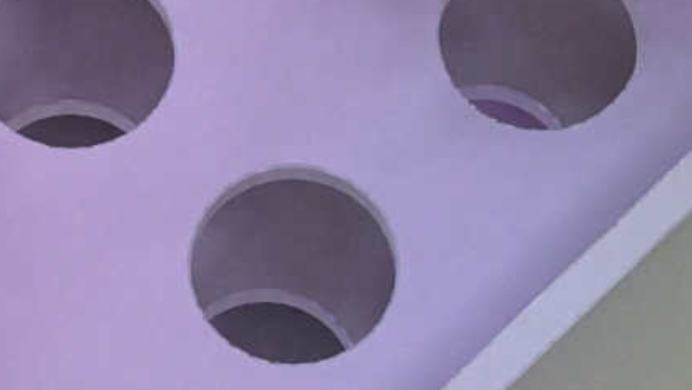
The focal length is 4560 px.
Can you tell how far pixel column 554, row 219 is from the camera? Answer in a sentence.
The camera sees pixel column 554, row 219 at a depth of 56.9 cm.
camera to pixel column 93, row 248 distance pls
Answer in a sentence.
From the lens, pixel column 93, row 248 is about 56.6 cm away.
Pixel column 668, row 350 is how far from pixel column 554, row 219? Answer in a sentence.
The segment joining pixel column 554, row 219 and pixel column 668, row 350 has a length of 3.9 cm.
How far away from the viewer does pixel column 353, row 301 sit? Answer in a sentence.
In camera coordinates, pixel column 353, row 301 has a depth of 64.2 cm.
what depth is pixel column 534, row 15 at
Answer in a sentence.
By my estimate, pixel column 534, row 15 is 65.7 cm from the camera.
